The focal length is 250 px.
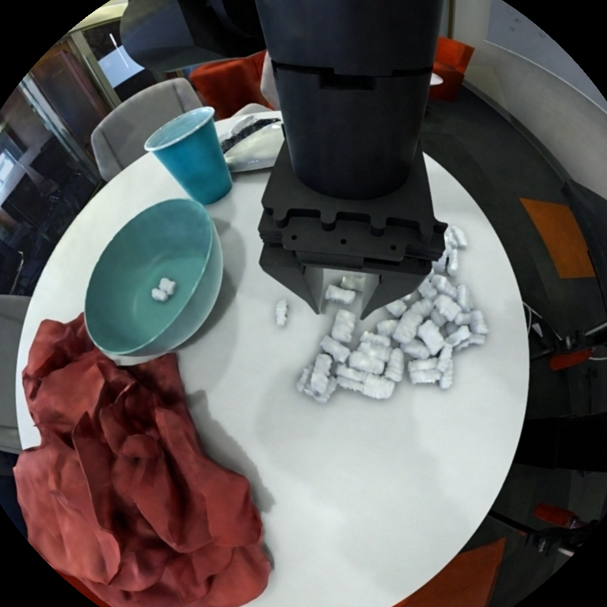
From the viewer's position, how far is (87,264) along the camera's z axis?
330 mm

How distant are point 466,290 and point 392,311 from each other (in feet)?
0.26

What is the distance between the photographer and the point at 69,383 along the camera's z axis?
0.17 m

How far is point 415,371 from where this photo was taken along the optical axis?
0.18 meters

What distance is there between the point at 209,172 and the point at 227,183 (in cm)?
4.0

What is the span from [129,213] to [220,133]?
24.5 centimetres

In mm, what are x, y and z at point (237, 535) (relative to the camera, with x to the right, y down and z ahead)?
(-43, 147, 107)

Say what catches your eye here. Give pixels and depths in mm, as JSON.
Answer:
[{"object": "red towel", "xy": [122, 511], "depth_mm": 102}, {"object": "teal bowl", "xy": [125, 307], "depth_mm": 246}, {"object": "blue plastic cup", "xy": [172, 144], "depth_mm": 209}]

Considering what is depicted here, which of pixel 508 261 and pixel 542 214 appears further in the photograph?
pixel 542 214

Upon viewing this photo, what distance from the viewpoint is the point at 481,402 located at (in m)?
0.17

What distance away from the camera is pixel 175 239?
271 mm

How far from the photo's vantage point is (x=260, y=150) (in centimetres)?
29.7

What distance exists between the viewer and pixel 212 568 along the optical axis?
0.10 meters

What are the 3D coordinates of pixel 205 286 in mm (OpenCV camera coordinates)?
(-76, -14, 186)

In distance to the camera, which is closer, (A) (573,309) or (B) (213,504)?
(B) (213,504)

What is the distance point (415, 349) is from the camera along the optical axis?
0.19m

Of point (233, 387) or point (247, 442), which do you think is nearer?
point (247, 442)

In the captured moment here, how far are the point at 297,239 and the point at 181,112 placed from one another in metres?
1.21
